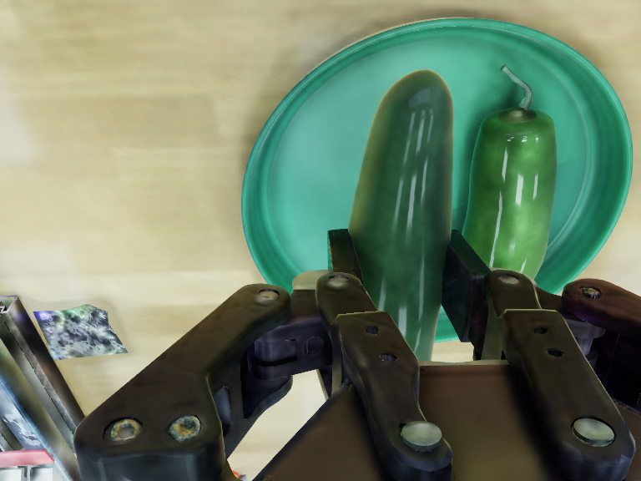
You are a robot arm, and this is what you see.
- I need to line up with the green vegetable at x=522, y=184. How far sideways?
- 63mm to the right
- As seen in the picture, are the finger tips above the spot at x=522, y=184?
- no
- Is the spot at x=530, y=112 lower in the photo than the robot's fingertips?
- no
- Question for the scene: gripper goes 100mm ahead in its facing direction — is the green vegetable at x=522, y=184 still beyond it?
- no
